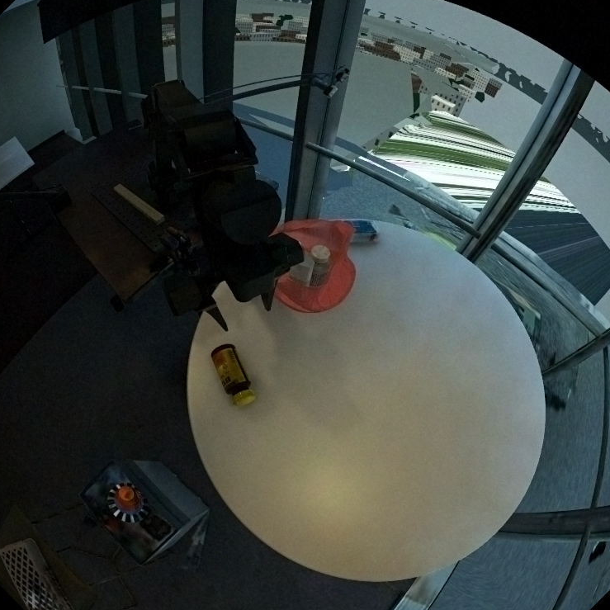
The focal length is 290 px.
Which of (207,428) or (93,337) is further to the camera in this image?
(93,337)

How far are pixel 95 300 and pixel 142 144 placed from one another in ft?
4.232

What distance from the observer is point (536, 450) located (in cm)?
48.8

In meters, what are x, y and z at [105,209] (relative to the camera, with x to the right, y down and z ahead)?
(-0.614, -0.291, 0.706)

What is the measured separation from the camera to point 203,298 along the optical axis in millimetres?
332

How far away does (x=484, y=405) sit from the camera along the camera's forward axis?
546mm

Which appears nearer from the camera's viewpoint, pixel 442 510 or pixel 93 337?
pixel 442 510

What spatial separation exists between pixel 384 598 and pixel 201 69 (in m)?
3.367

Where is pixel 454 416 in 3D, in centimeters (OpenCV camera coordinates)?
(31.7, 23.8, 52.7)

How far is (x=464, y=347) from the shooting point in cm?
62.5

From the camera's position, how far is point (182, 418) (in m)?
1.394

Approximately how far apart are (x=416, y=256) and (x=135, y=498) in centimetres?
118.9

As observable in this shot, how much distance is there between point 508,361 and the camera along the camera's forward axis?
2.028ft

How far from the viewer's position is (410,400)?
53.8 centimetres

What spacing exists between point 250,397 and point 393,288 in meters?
0.431

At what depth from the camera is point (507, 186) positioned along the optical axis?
0.966m

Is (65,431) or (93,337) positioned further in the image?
(93,337)

